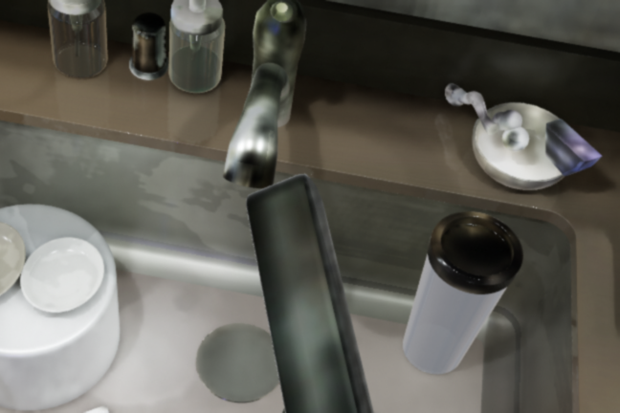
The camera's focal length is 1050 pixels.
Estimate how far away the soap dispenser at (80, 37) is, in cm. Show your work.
Actual size ≈ 6.4 cm
Endpoints: (50, 39), (107, 37)
Size in the image = √((107 − 50)² + (39 − 37)²) = 57 px
Distance = focal length × actual size ÷ size in the image = 1050 × 6.4 ÷ 57 = 117.9 cm
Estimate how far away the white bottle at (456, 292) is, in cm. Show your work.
Actual size ≈ 9.1 cm
Endpoints: (423, 271), (489, 314)
Size in the image = √((489 − 423)² + (314 − 271)²) = 79 px
Distance = focal length × actual size ÷ size in the image = 1050 × 9.1 ÷ 79 = 120.9 cm
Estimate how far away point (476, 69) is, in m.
1.222
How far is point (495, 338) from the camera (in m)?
1.327
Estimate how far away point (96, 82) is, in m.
1.242
